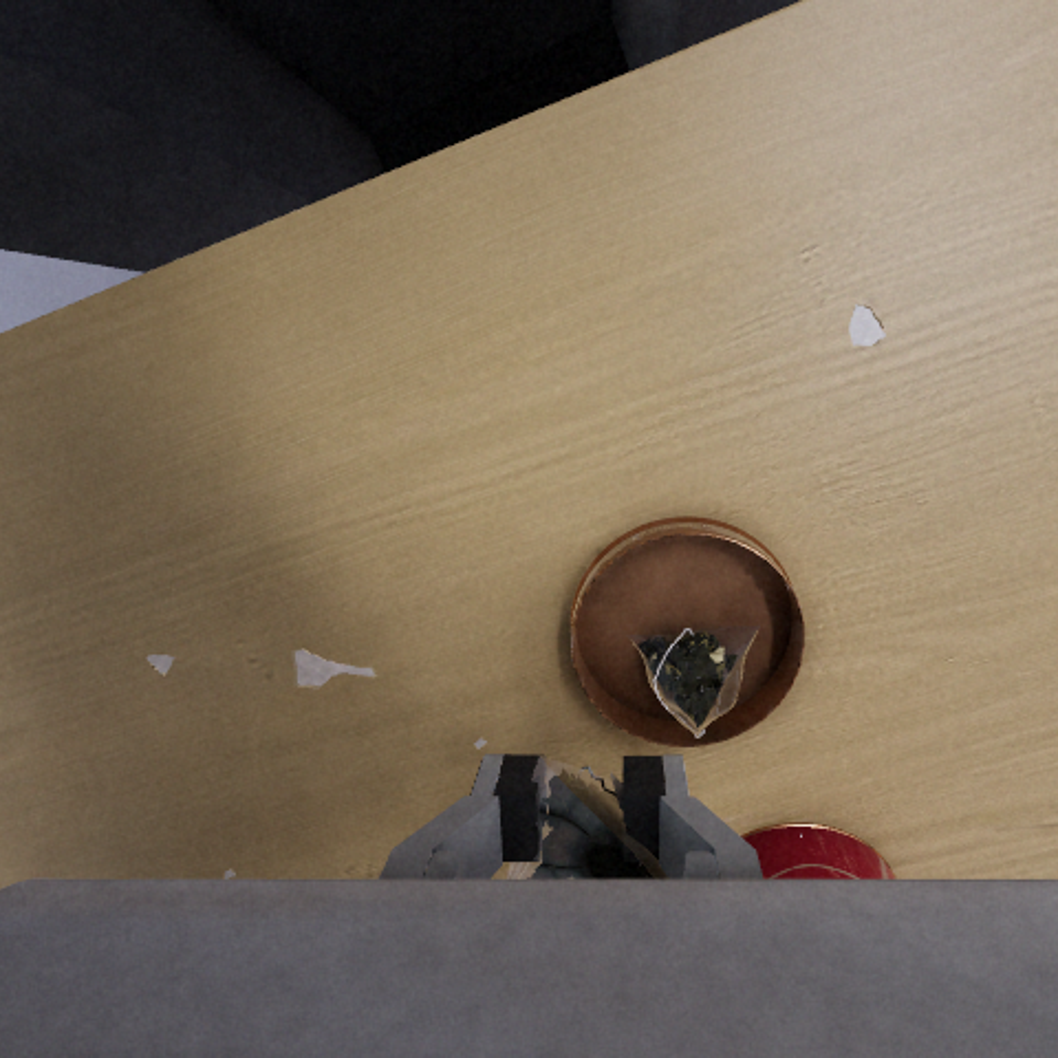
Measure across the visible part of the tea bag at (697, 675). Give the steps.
Actual span ≈ 3.9 cm
Opposite edges: (693, 630), (704, 731)
Apparent span = sqrt((704 - 693)^2 + (731 - 630)^2) = 102 px
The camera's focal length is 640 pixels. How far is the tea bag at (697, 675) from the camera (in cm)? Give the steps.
Depth = focal length * actual span / apparent span = 640 * 3.9 / 102 = 24.5 cm
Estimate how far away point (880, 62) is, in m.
0.210
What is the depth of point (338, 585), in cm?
25.9
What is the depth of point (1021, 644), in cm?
26.5
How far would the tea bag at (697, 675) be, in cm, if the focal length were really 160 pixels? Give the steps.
Depth = focal length * actual span / apparent span = 160 * 3.9 / 102 = 6.1 cm
